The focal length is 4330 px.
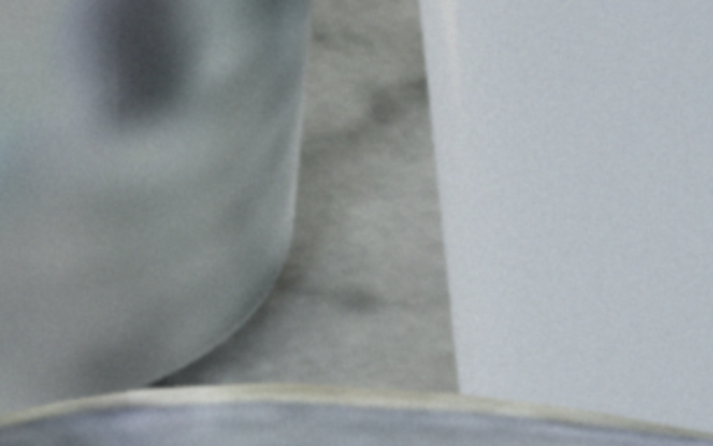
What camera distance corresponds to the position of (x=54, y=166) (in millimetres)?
394

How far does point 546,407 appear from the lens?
28.1cm

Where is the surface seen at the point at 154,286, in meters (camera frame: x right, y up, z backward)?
(-0.019, -0.006, -0.409)

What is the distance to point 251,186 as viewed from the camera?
0.415 metres

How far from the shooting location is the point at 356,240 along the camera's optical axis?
44.1 centimetres

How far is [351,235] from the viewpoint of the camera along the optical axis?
1.450 feet

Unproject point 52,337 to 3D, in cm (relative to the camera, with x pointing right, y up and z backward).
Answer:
(-2.9, -1.1, -40.6)

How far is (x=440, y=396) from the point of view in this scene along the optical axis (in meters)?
0.285

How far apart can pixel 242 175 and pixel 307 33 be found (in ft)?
0.056

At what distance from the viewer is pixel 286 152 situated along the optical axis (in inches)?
16.59

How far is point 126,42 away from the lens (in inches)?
15.36

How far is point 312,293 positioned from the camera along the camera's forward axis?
1.420ft

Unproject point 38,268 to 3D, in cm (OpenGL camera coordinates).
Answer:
(-2.9, -0.4, -40.1)
